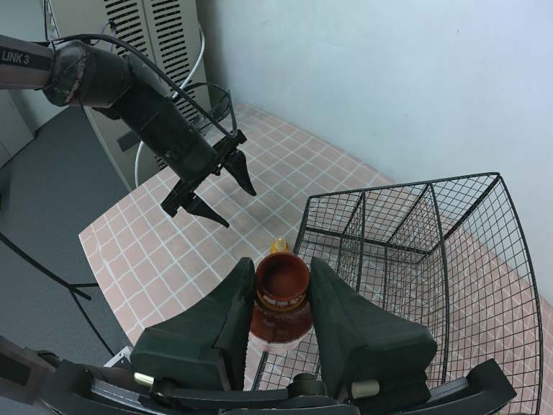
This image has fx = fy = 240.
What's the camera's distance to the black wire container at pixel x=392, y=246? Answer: 0.361m
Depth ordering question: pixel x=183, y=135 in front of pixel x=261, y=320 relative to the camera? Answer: no
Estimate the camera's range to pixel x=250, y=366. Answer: 0.292m
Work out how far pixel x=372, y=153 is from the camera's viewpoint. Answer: 0.513m
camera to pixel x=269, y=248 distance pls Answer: 0.410m
